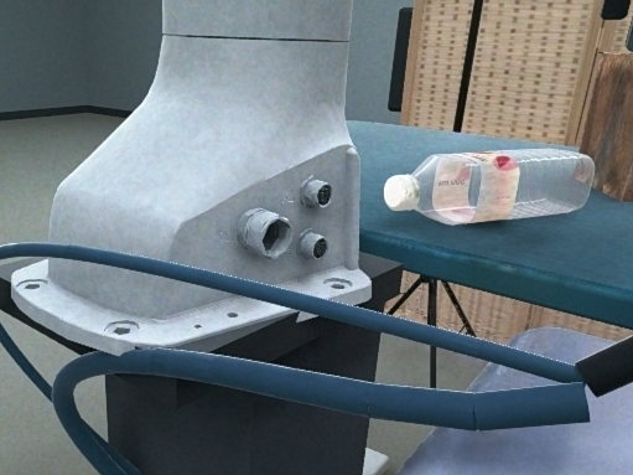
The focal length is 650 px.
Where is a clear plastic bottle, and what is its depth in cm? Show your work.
Position in the image: (556, 173)
Edge pixels: (501, 150), (505, 219)
Apparent size = √((505 - 501)² + (219 - 150)²) = 69 px
Actual size ≈ 6.6 cm
Distance = focal length · actual size / apparent size = 650 · 6.6 / 69 = 62.2 cm
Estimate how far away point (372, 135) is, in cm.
110.2
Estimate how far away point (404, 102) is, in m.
1.890
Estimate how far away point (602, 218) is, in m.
0.632
